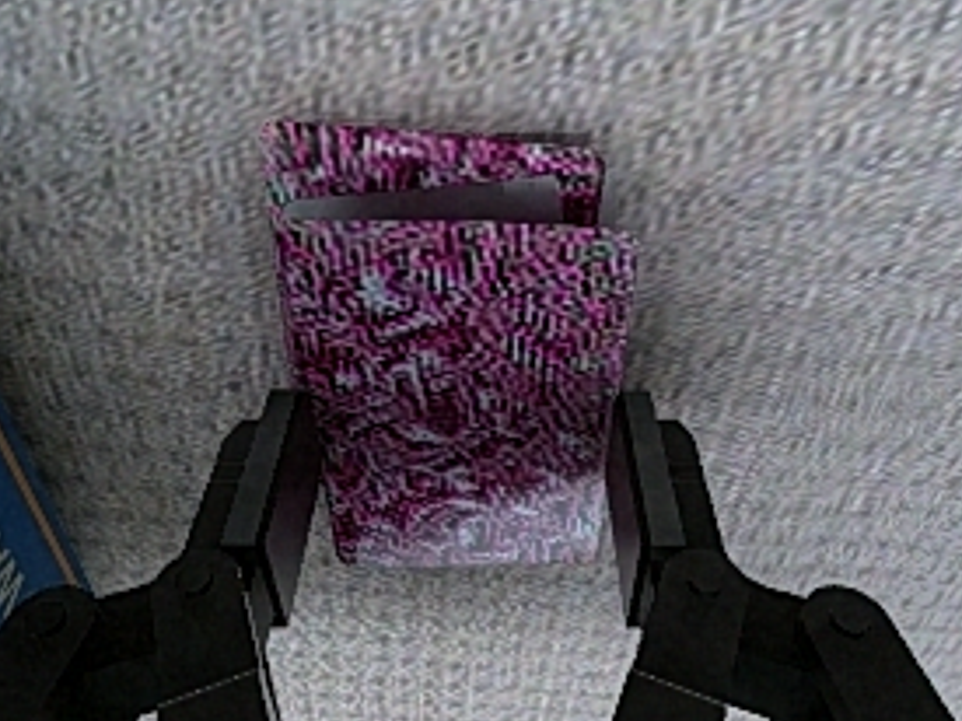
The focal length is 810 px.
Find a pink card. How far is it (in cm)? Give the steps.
Position in the image: (481, 323)
Edge pixels: (308, 391), (615, 396)
Size in the image = sqrt((615 - 308)**2 + (396 - 391)**2) = 307 px
Real size ~ 5.6 cm
Distance = focal length * real size / size in the image = 810 * 5.6 / 307 = 14.8 cm
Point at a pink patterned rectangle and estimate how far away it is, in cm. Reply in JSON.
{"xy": [578, 183], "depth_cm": 13.6}
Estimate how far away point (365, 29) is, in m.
0.126
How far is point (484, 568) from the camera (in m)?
0.212
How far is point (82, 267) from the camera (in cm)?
15.3
